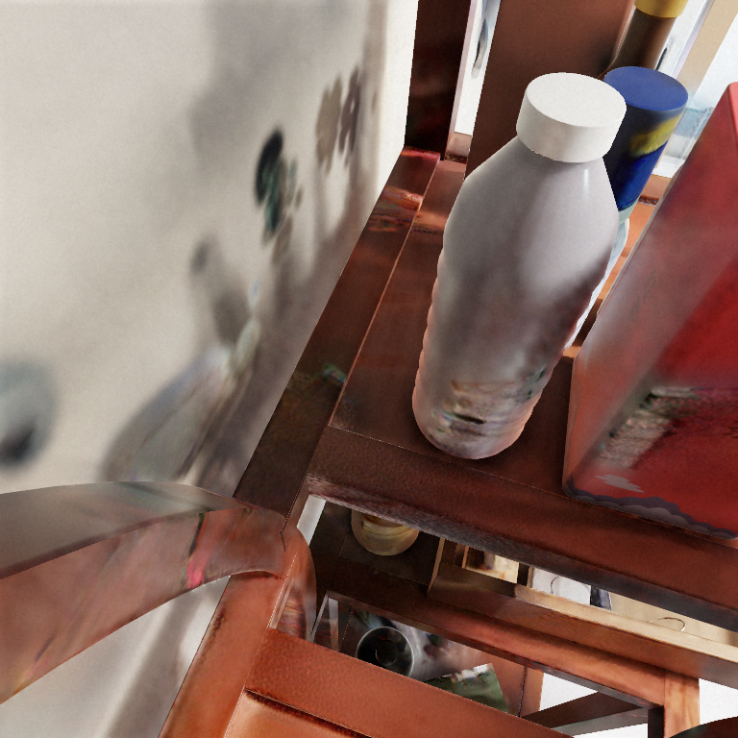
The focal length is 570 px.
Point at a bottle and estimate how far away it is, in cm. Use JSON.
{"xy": [528, 255], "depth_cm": 18.1}
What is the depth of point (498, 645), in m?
0.486
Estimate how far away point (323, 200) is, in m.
0.386
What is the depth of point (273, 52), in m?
0.257
